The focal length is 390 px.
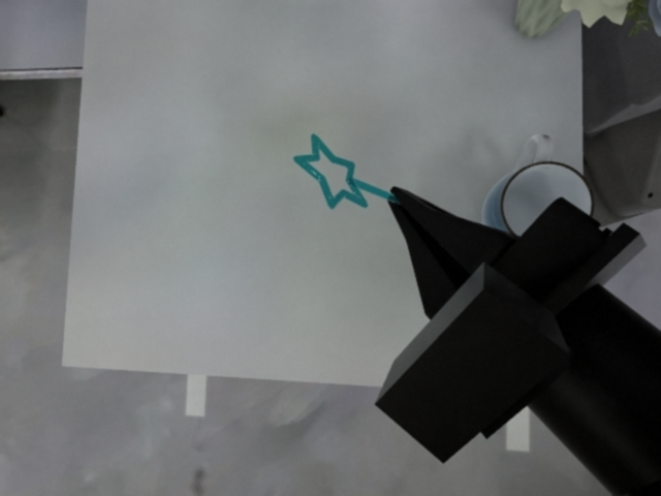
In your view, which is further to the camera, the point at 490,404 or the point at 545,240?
the point at 545,240

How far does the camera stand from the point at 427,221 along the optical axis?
0.18 m

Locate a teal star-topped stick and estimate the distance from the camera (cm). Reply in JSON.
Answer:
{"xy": [326, 192], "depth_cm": 16.9}

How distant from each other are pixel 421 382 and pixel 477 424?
1.6 cm

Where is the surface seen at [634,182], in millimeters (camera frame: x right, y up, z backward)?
(617, 133, -798)

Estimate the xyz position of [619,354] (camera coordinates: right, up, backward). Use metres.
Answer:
(0.099, -0.037, -0.135)

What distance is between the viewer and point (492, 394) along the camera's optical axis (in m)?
0.09

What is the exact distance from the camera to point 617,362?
13.4 cm

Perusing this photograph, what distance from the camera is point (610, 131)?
32.06 inches

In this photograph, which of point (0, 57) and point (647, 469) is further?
point (0, 57)

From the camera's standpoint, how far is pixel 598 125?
0.59 meters

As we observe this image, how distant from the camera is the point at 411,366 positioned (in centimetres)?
9.6

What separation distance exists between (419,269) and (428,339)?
86mm

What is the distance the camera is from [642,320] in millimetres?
146

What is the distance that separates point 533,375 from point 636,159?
91.9cm

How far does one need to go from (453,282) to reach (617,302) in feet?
0.20

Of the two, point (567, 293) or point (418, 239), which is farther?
point (418, 239)

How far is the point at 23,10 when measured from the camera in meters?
1.23
